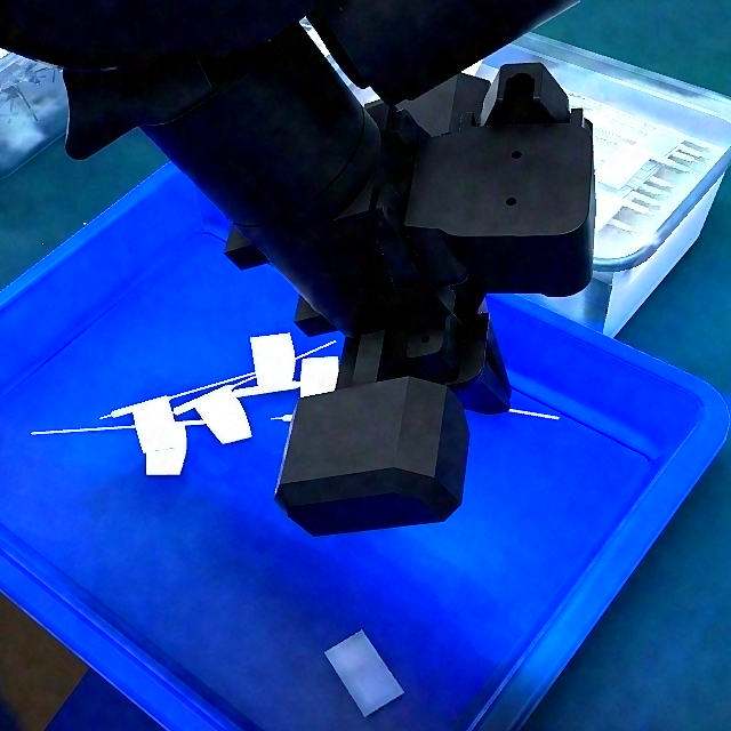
Looking through the camera, the pale flat rectangle near (351, 666) is about 15.4 inches away.
Relative to the camera, the white tabbed rod near (151, 412) sits at a depth of 18.8 inches.
A straight line from the pale flat rectangle near (351, 666) to the white tabbed rod near (151, 412) would be 5.9 inches long.
